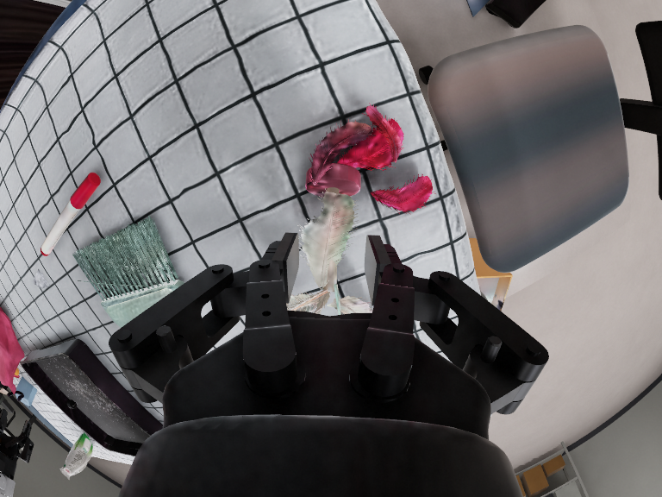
Q1. From the camera's point of view, is the green hand brush at [121, 313] or the black tray at [60, 381] farther away?
A1. The black tray

Q2. From the camera's point of view, is the chair at [521, 113] or the white bag at [86, 449] farther away?
A2. The white bag

Q3. From the camera's point of view, is the surface at [92, 242] or the surface at [315, 158] farther away?
A3. The surface at [92, 242]

Q4. From the camera's point of view, is the surface at [227, 273] or the surface at [497, 157] farther away?
A4. The surface at [497, 157]

Q5. From the camera's point of view, is the surface at [121, 427] or the surface at [340, 244] farther away?
A5. The surface at [121, 427]

Q6. How far back from the lens is the surface at [515, 212]?
A6. 44.2 cm

Q7. need distance the chair at [521, 113] to the green hand brush at [121, 313]
A7. 61.8 cm

